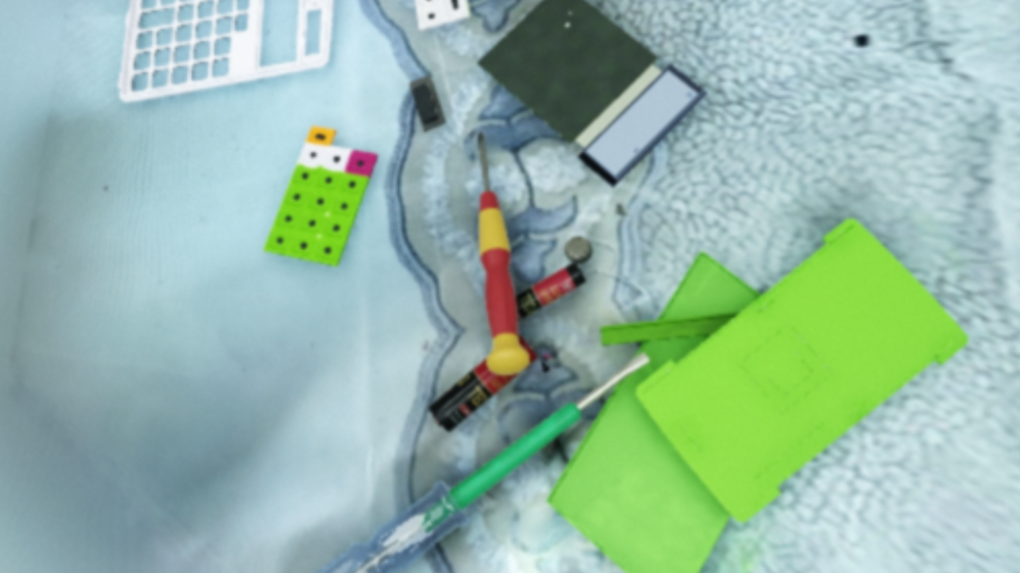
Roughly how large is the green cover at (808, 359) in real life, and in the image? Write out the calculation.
Real size ≈ 11.5 cm
Edges: (685, 459), (913, 276)
Size in pixels = √((913 - 685)² + (459 - 276)²) = 292 px
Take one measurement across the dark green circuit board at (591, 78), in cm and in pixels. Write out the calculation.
Real size ≈ 5.6 cm
Edges: (548, 125), (630, 37)
Size in pixels = √((630 - 548)² + (125 - 37)²) = 120 px
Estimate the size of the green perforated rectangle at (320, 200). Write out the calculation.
Real size ≈ 5.6 cm
Edges: (299, 259), (340, 148)
Size in pixels = √((340 - 299)² + (259 - 148)²) = 118 px
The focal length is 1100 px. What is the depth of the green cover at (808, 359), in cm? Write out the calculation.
Depth = focal length × real size / size in pixels = 1100 × 11.5 / 292 = 43.3 cm
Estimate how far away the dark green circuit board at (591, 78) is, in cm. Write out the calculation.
Depth = focal length × real size / size in pixels = 1100 × 5.6 / 120 = 51.3 cm
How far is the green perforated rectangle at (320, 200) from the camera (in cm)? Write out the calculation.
Depth = focal length × real size / size in pixels = 1100 × 5.6 / 118 = 52.2 cm
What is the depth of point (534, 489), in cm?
43.5
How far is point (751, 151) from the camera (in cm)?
47.3
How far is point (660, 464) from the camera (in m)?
0.427
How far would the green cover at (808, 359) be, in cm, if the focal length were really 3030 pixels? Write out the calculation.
Depth = focal length × real size / size in pixels = 3030 × 11.5 / 292 = 119.3 cm
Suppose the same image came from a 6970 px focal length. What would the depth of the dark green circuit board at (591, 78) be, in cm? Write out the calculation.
Depth = focal length × real size / size in pixels = 6970 × 5.6 / 120 = 325.3 cm
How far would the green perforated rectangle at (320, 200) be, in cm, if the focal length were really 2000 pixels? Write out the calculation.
Depth = focal length × real size / size in pixels = 2000 × 5.6 / 118 = 94.9 cm
